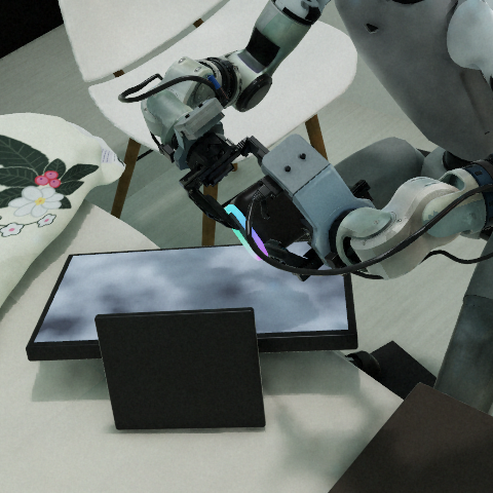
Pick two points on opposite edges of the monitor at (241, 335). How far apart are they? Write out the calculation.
True size ≈ 39.6 cm
Opposite edges: (29, 339), (357, 333)
Apparent size = √((357 − 29)² + (339 − 333)²) = 328 px
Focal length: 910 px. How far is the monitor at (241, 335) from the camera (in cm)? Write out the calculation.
Distance from the camera = focal length × true size ÷ apparent size = 910 × 39.6 ÷ 328 = 109.9 cm
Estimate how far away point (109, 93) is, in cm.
174.7
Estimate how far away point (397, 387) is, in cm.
160.0
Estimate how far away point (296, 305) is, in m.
1.115
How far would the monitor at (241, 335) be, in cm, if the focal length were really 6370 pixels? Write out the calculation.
Distance from the camera = focal length × true size ÷ apparent size = 6370 × 39.6 ÷ 328 = 769.1 cm
